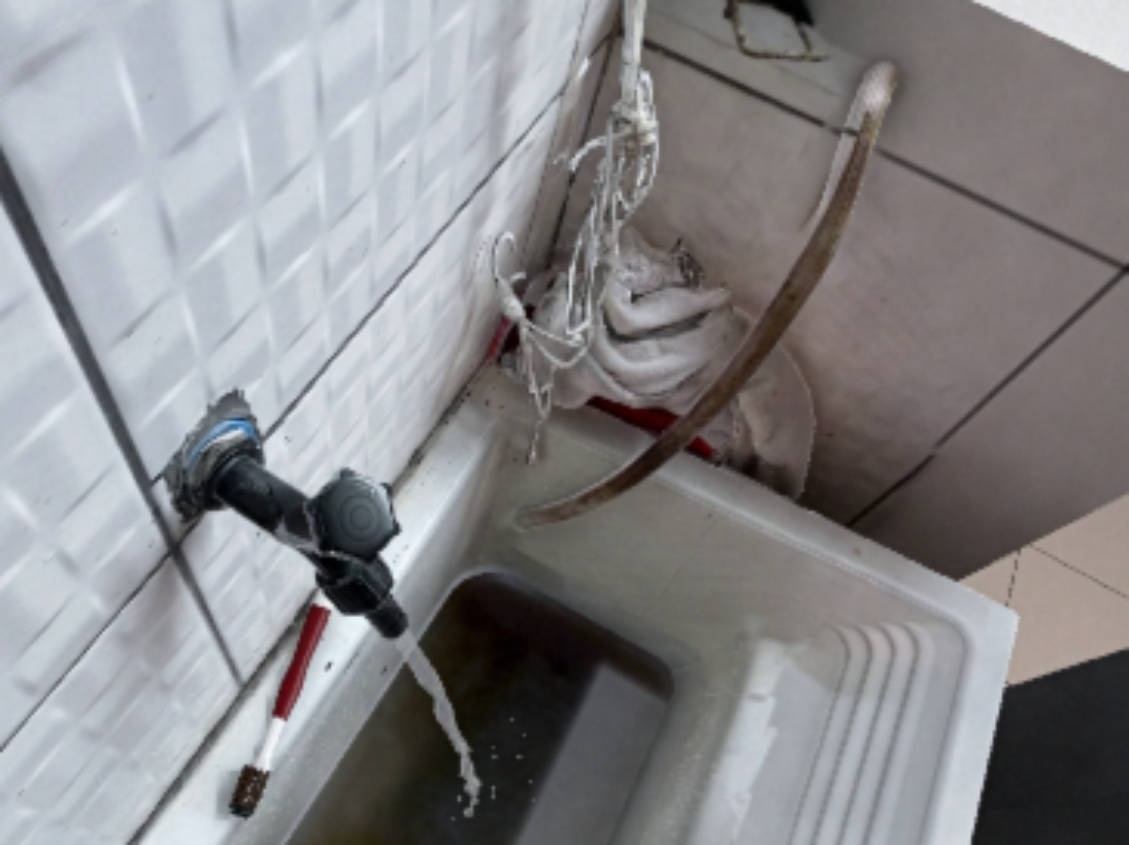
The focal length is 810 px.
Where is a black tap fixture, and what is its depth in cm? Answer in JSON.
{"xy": [354, 530], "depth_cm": 25.7}
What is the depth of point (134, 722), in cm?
37.6
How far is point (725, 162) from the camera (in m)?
0.542
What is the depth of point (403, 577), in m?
0.567
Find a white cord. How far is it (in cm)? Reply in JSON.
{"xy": [629, 150], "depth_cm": 41.5}
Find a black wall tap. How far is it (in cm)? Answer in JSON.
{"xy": [218, 462], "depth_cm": 29.1}
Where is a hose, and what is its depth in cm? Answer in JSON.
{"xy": [864, 116], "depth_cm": 44.7}
